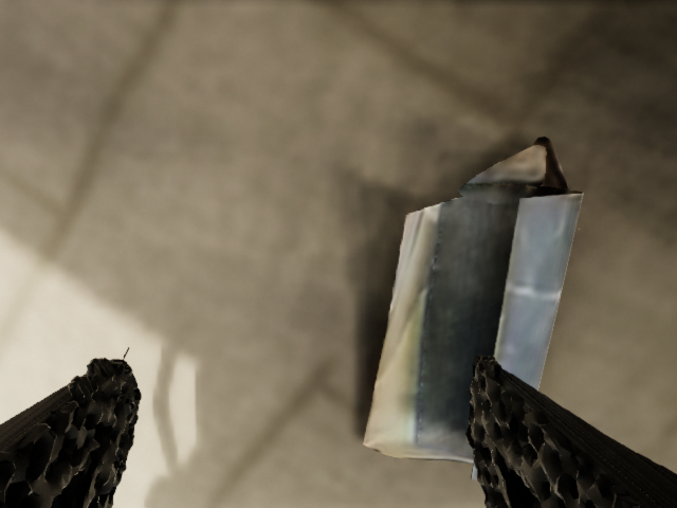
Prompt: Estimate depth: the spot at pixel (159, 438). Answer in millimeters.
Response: 184 mm

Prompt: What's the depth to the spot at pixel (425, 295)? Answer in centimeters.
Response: 16 cm

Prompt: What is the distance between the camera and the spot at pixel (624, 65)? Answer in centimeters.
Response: 14 cm

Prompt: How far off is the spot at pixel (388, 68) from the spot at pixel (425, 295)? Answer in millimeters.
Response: 74 mm

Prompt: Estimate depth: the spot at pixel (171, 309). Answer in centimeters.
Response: 17 cm

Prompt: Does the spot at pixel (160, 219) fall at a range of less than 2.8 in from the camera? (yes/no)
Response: no

